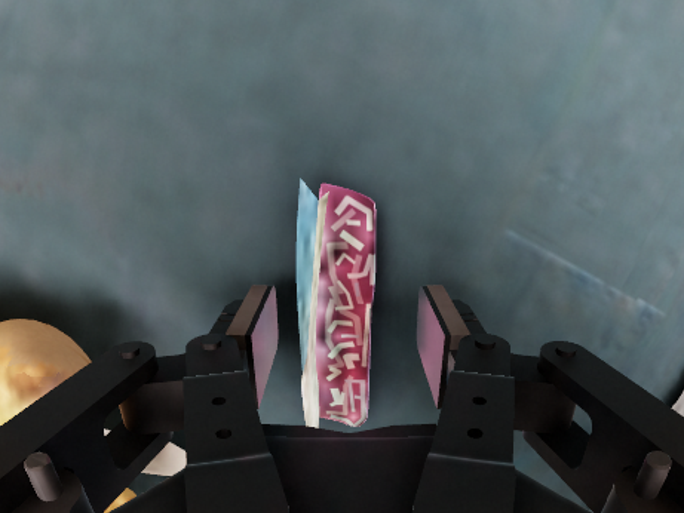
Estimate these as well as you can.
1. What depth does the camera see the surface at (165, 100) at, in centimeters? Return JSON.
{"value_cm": 13.9}
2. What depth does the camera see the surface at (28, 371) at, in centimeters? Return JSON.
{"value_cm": 10.6}
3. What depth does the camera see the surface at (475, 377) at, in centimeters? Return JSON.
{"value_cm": 8.1}
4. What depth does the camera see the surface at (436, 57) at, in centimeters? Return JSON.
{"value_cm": 13.5}
